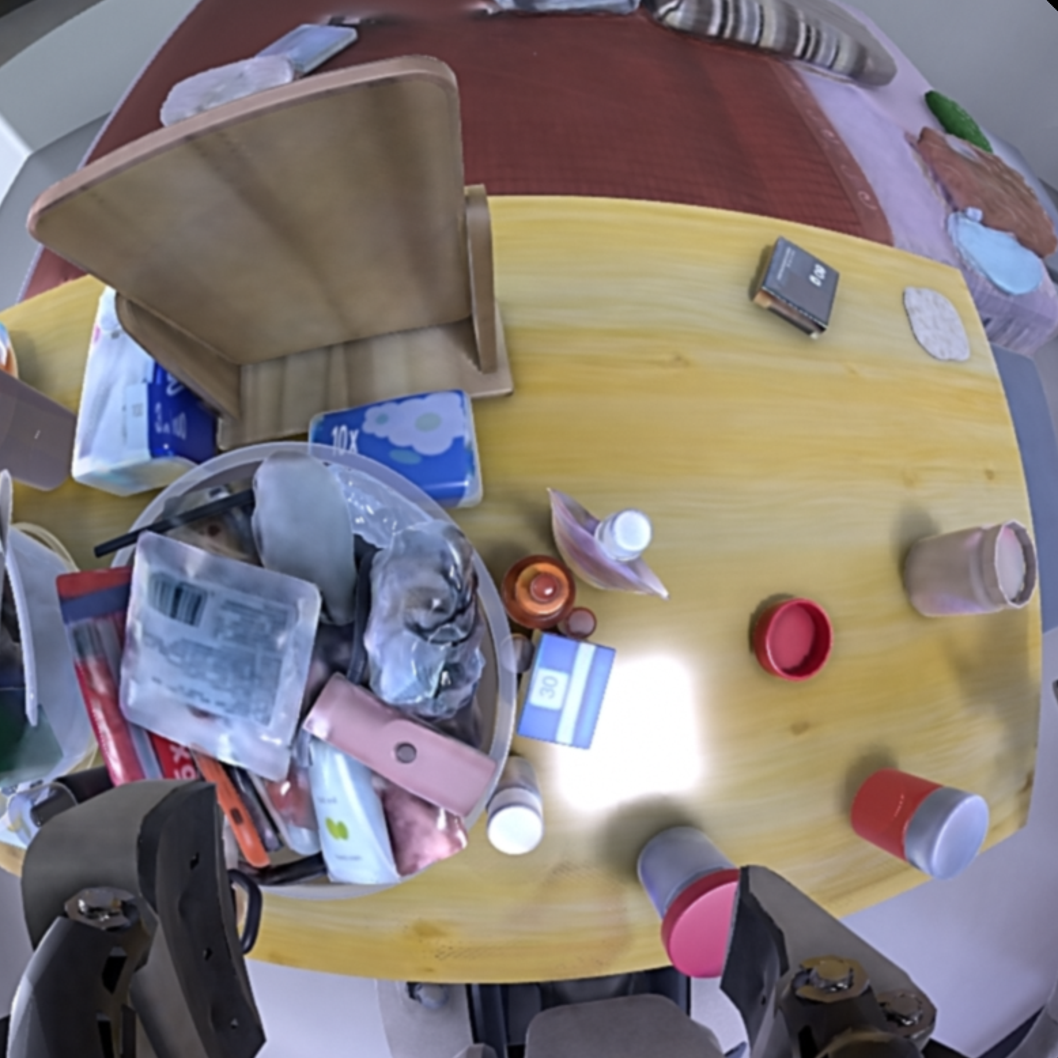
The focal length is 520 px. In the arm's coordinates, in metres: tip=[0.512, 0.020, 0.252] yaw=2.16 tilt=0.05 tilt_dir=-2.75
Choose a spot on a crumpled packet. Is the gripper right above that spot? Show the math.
Crumpled packet: at (429, 618)
Spot straight below the gripper: (496, 727)
Error right in the picture ≈ -0.027 m
Error up in the picture ≈ 0.054 m
Picture right, in the arm's axes = (cos(yaw), sin(yaw)) = (cos(2.16), sin(2.16)) = (-0.556, 0.831)
Picture up, in the arm's axes = (-sin(yaw), cos(yaw)) = (-0.831, -0.556)
Move = error right * picture right + error up * picture up = -0.027 * (-0.556, 0.831) + 0.054 * (-0.831, -0.556) = (-0.030, -0.052) m
New position = tip + move = (0.512, 0.020) + (-0.030, -0.052) = (0.482, -0.032) m
Distance to move = sqrt((-0.030)^2 + (-0.052)^2) = 0.060 m
Lined up (within 0.02 m)? 0.060 >= 0.02, so no
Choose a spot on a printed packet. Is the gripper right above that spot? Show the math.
Printed packet: at (233, 656)
Spot straight below the gripper: (496, 727)
Error right in the picture ≈ -0.117 m
Error up in the picture ≈ 0.034 m
Picture right, in the arm's axes = (cos(yaw), sin(yaw)) = (cos(2.16), sin(2.16)) = (-0.556, 0.831)
Picture up, in the arm's axes = (-sin(yaw), cos(yaw)) = (-0.831, -0.556)
Move = error right * picture right + error up * picture up = -0.117 * (-0.556, 0.831) + 0.034 * (-0.831, -0.556) = (0.037, -0.116) m
New position = tip + move = (0.512, 0.020) + (0.037, -0.116) = (0.549, -0.096) m
Distance to move = sqrt(0.037^2 + (-0.116)^2) = 0.122 m
Lined up (within 0.02 m)? 0.122 >= 0.02, so no
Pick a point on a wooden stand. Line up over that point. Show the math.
Wooden stand: at (244, 271)
Spot straight below the gripper: (496, 727)
Error right in the picture ≈ -0.120 m
Error up in the picture ≈ 0.211 m
Picture right, in the arm's axes = (cos(yaw), sin(yaw)) = (cos(2.16), sin(2.16)) = (-0.556, 0.831)
Picture up, in the arm's axes = (-sin(yaw), cos(yaw)) = (-0.831, -0.556)
Move = error right * picture right + error up * picture up = -0.120 * (-0.556, 0.831) + 0.211 * (-0.831, -0.556) = (-0.109, -0.217) m
New position = tip + move = (0.512, 0.020) + (-0.109, -0.217) = (0.403, -0.197) m
Distance to move = sqrt((-0.109)^2 + (-0.217)^2) = 0.243 m
Lined up before moving (within 0.02 m)? 0.243 >= 0.02, so no
